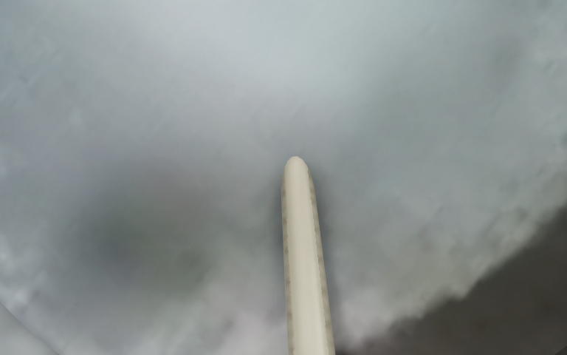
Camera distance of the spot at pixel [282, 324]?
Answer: 20.0 centimeters.
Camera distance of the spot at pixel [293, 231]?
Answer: 19.1 centimeters.
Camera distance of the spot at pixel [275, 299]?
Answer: 20.1 centimeters.
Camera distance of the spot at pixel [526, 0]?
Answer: 20.6 centimeters.
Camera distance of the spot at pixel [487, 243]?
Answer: 19.9 centimeters.
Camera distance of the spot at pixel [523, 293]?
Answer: 19.6 centimeters.
